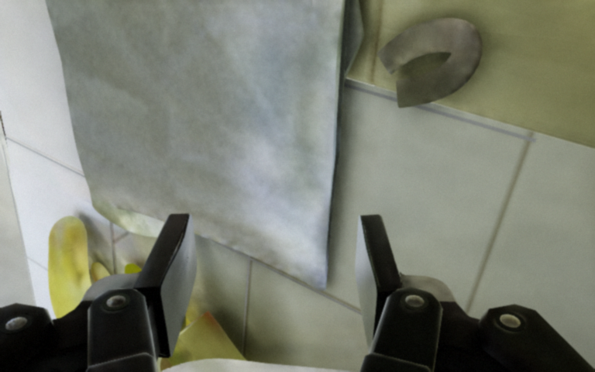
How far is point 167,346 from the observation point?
12.5cm

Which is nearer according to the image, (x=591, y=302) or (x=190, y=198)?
(x=591, y=302)

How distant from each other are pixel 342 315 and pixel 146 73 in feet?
0.480

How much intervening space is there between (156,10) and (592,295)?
0.198m

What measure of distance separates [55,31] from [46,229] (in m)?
0.178

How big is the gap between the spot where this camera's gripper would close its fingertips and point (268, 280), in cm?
11.9

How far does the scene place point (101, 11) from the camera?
22.8cm

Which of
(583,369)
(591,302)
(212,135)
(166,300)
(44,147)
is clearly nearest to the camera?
(583,369)

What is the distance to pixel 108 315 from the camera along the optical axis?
0.348 ft

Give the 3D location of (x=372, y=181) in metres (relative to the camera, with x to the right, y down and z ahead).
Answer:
(0.031, -0.002, 0.214)

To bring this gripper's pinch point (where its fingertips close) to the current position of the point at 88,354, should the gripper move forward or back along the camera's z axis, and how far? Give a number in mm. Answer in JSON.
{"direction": "back", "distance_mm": 61}

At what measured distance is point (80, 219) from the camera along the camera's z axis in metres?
0.352

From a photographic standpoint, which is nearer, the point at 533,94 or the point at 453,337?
the point at 453,337

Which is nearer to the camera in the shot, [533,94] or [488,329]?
[488,329]

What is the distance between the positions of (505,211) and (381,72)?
68 millimetres

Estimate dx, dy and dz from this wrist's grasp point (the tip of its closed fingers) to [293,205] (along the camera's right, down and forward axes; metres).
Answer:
(0.005, -0.007, 0.068)

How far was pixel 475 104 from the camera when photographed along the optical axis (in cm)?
17.4

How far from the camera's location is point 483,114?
0.175m

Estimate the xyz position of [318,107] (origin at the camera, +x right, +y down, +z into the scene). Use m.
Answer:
(0.008, -0.030, 0.196)

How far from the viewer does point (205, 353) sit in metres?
0.281

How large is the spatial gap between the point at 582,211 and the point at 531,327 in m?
0.088

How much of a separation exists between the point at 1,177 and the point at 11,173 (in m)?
0.461

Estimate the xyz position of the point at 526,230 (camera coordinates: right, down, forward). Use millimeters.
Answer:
(83, 16, 187)

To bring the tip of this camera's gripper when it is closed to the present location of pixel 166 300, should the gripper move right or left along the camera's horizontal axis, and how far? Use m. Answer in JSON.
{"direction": "left", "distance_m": 0.025}

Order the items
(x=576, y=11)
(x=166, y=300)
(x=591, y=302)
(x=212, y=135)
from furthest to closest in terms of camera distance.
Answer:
(x=212, y=135)
(x=591, y=302)
(x=576, y=11)
(x=166, y=300)

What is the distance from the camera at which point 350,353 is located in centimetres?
26.0

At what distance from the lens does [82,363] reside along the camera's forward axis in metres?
0.107
